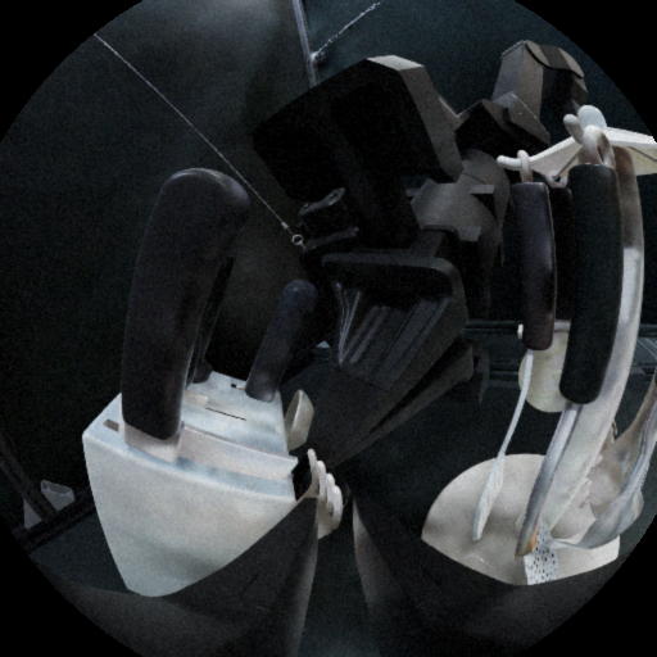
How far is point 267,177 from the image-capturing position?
1.138 feet

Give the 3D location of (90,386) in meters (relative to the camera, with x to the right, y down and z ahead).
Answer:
(-0.219, 0.054, 0.163)

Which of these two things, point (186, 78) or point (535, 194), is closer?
point (535, 194)

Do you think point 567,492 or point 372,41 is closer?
point 567,492

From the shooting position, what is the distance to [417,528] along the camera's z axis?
0.408 feet

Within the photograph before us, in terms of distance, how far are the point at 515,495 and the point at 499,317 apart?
431 millimetres

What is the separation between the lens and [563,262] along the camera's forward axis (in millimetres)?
74

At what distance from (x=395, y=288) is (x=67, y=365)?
0.26 metres

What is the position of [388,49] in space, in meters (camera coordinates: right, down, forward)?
(0.124, -0.579, 0.302)

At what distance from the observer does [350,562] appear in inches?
4.29

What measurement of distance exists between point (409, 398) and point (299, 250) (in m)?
0.37

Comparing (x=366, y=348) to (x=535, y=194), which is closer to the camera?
(x=535, y=194)

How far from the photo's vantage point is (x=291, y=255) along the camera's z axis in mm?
405

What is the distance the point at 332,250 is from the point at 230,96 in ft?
1.17

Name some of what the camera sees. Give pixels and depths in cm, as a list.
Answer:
- black handled kitchen utensil (588,289): 3.6 cm
- toy slotted turner (528,220): 6.0 cm
- black handled knife (152,375): 4.1 cm

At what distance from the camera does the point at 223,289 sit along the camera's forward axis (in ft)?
0.32

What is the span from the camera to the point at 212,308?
0.10 m

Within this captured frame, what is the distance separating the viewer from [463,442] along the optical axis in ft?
0.62
